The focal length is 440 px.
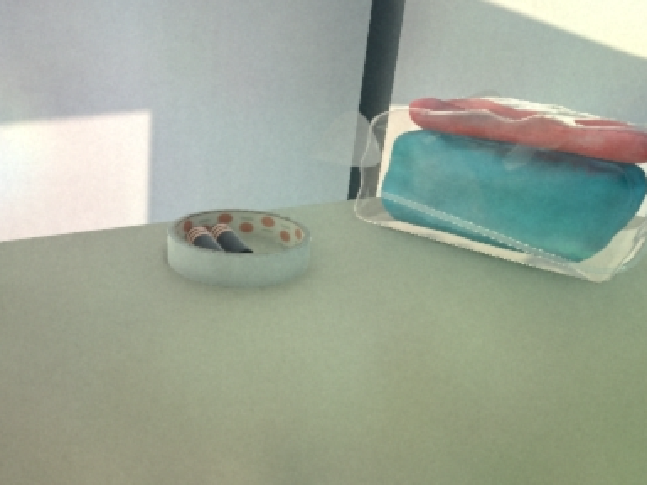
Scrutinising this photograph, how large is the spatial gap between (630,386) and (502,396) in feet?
0.20

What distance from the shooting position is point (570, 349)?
0.21 metres

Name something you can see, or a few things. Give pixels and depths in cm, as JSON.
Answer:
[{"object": "package", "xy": [545, 189], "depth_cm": 27.0}]

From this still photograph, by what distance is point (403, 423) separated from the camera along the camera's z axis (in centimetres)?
15.4

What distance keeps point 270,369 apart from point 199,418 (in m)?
0.04

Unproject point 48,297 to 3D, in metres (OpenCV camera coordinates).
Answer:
(-0.130, 0.026, 0.207)

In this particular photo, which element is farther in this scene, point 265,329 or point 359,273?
point 359,273

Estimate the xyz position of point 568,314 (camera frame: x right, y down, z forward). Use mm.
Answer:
(136, 40, 248)

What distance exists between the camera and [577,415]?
16.8 centimetres

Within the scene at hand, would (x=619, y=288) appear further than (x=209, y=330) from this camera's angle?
Yes

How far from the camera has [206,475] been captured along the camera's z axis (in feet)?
0.41

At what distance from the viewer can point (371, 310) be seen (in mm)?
227

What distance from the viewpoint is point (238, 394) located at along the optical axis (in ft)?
0.52

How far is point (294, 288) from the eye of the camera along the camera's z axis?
0.24 metres

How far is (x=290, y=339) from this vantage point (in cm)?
19.5

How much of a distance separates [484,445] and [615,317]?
0.15 meters

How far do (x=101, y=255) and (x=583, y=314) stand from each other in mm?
277

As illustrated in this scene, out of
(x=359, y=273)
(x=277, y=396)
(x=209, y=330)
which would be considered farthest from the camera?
(x=359, y=273)
